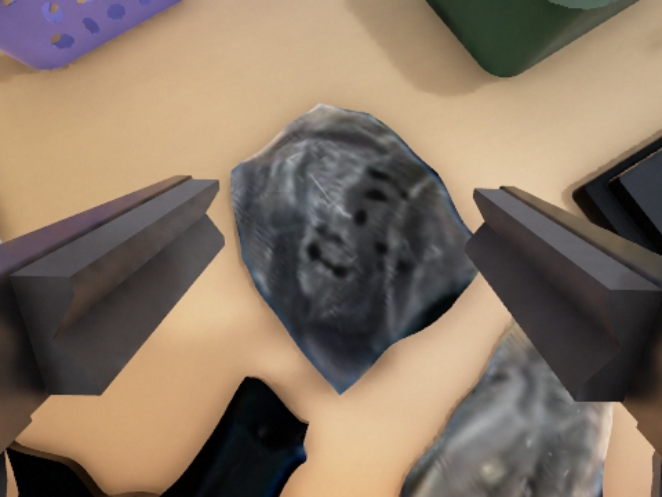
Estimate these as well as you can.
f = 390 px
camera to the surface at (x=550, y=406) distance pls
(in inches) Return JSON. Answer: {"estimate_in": 5.4}
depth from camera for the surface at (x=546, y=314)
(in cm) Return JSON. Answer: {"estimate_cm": 6.9}
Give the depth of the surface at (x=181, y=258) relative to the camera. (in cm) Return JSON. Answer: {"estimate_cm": 9.1}
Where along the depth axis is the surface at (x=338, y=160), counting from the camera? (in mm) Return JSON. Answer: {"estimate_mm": 155}
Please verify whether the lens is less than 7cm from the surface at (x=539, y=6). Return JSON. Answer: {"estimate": false}
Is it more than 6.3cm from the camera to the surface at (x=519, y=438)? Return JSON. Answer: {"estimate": true}
